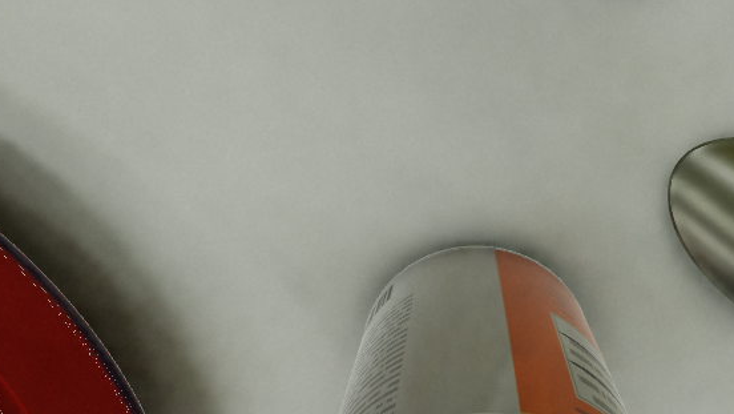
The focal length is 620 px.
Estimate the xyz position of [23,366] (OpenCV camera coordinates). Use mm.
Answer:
(-87, 41, 177)

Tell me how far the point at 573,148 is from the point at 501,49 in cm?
3.2

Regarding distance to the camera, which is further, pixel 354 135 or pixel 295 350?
pixel 295 350

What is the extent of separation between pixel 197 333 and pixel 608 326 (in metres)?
0.116

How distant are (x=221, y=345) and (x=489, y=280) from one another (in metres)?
0.085

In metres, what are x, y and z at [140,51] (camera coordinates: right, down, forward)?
(-0.056, -0.040, 0.164)

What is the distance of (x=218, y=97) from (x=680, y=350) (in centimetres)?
14.3

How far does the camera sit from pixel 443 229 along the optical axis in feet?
0.548

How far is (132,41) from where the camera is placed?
6.45 inches

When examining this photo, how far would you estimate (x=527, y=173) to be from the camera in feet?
0.522

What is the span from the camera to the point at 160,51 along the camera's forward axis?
163 mm

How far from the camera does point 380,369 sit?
0.123 meters

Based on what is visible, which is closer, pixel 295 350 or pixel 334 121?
pixel 334 121

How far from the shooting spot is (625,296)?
0.542 feet

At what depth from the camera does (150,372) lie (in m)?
0.192

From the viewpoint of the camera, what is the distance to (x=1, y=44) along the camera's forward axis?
0.554 feet

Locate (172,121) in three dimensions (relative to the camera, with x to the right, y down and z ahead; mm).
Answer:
(-50, -23, 169)

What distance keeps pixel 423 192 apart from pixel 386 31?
0.140 feet

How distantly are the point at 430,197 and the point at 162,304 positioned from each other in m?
0.081

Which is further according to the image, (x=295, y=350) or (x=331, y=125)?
(x=295, y=350)

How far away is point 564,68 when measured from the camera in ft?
0.491
